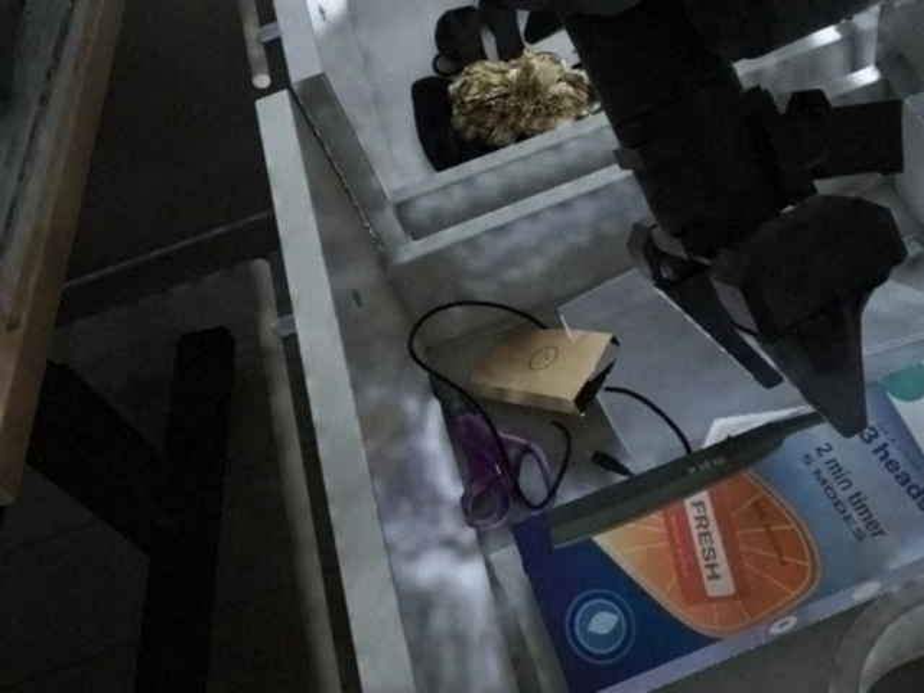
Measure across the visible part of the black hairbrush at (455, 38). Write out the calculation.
Real span ≈ 3.8 cm
Opposite edges: (434, 43), (481, 34)
Span in the image = sqrt((481 - 434)^2 + (43 - 34)^2) = 48 px
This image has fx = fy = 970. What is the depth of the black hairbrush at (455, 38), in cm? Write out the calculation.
Distance from the camera = focal length * real span / span in the image = 970 * 3.8 / 48 = 76.8 cm
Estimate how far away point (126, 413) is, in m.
1.453
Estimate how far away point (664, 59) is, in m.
0.381
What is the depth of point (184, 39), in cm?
126.9
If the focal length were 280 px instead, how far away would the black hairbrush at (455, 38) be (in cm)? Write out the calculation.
Distance from the camera = focal length * real span / span in the image = 280 * 3.8 / 48 = 22.2 cm
